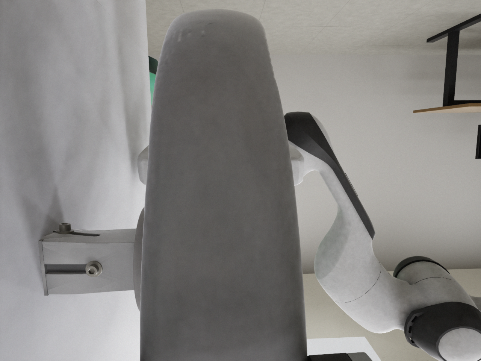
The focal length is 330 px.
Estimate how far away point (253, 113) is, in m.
0.092
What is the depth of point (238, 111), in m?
0.091
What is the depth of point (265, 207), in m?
0.082
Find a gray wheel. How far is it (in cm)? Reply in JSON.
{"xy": [241, 308], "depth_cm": 7.5}
